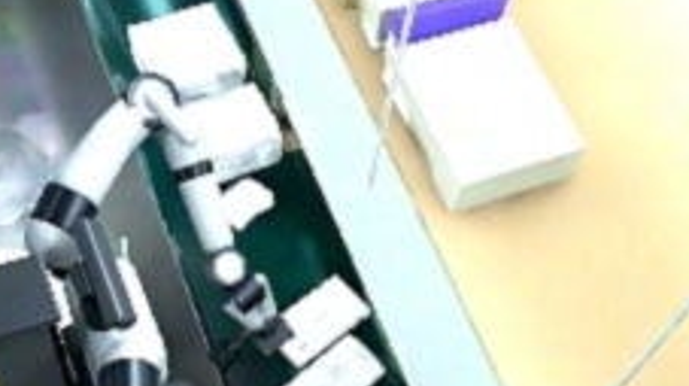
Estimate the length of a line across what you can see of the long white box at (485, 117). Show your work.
Physical size ~ 27.0 cm
Opposite edges: (443, 36), (524, 191)
Size in pixels = sqrt((524 - 443)**2 + (191 - 36)**2) = 175 px
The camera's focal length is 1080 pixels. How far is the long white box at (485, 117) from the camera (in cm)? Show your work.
Distance from the camera = focal length * physical size / size in pixels = 1080 * 27.0 / 175 = 166.6 cm
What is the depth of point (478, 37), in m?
1.656
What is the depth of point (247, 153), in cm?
211.6
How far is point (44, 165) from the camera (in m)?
2.937
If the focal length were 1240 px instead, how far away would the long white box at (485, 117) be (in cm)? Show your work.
Distance from the camera = focal length * physical size / size in pixels = 1240 * 27.0 / 175 = 191.3 cm
